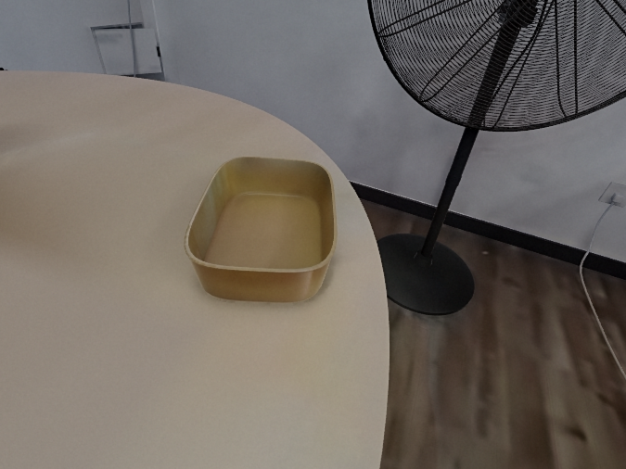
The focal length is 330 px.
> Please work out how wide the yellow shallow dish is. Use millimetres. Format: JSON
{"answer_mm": 121}
